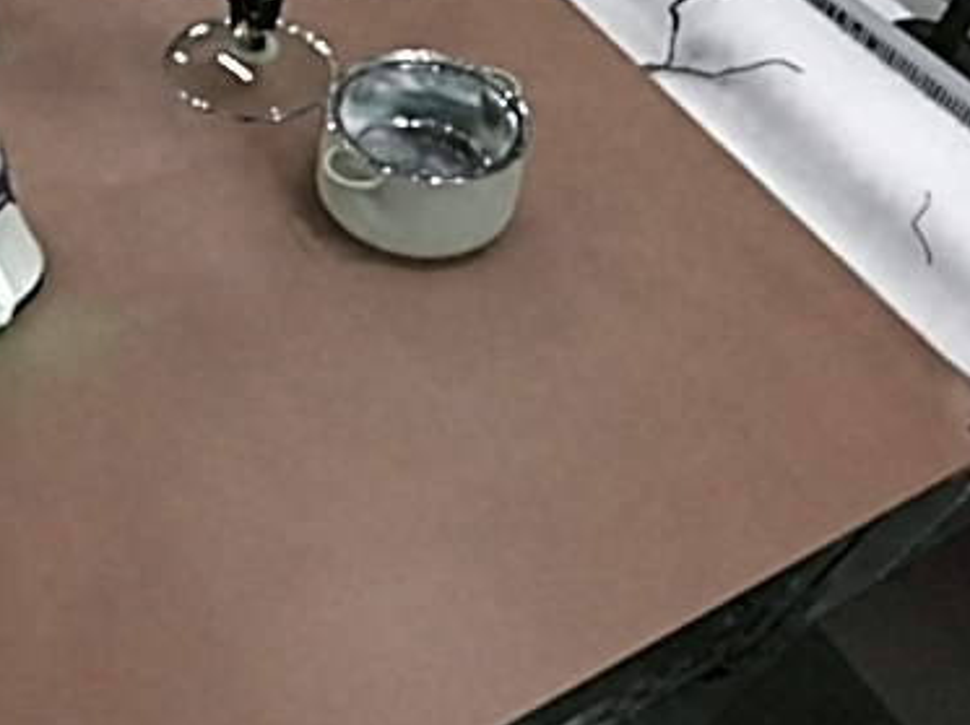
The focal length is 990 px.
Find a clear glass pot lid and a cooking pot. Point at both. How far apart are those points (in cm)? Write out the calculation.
Clear glass pot lid: at (243, 87), depth ≈ 124.9 cm
Cooking pot: at (451, 144), depth ≈ 127.4 cm
Difference in the image plane ≈ 27.0 cm
Depth difference = 127.4 - 124.9 = 2.5 cm
Distance = √(difference in the image plane² + depth difference²) = √(27.0² + 2.5²) = 27.1 cm
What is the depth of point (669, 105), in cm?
148.6
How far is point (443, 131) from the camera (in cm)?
128.7
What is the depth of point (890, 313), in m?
1.27
